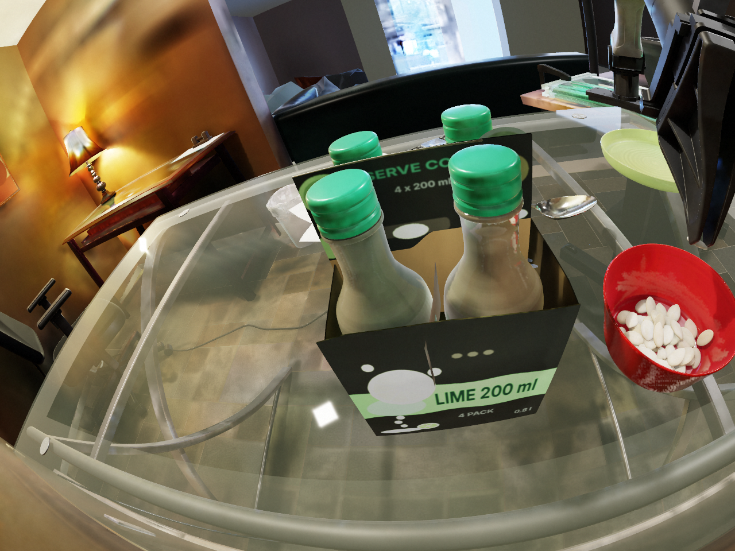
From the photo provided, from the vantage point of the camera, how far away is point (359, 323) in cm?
14.3

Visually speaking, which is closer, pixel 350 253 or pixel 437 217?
pixel 350 253

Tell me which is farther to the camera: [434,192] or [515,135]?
[434,192]

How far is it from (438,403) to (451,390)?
0.052 feet

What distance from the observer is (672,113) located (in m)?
0.12

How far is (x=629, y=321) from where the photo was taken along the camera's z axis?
195 millimetres

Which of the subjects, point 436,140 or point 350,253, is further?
point 436,140

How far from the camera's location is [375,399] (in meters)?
0.17

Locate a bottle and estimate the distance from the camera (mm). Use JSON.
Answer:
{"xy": [351, 233], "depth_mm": 117}

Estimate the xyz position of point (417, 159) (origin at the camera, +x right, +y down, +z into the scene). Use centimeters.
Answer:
(2.1, -4.9, 13.1)

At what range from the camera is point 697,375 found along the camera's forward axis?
0.11m

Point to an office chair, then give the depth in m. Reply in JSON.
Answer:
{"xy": [28, 347], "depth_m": 0.804}

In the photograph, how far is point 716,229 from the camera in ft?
0.37

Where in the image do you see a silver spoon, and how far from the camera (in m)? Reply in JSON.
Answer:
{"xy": [557, 211], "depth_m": 0.320}

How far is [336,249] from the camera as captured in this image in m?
0.13

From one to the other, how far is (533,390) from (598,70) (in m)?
1.17

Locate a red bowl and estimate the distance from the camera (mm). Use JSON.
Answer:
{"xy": [625, 287], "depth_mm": 209}

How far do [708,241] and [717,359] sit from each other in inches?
3.29

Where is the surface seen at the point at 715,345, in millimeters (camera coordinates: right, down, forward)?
(252, 51, 137)

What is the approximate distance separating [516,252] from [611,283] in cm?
14.9

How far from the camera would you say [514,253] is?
118mm
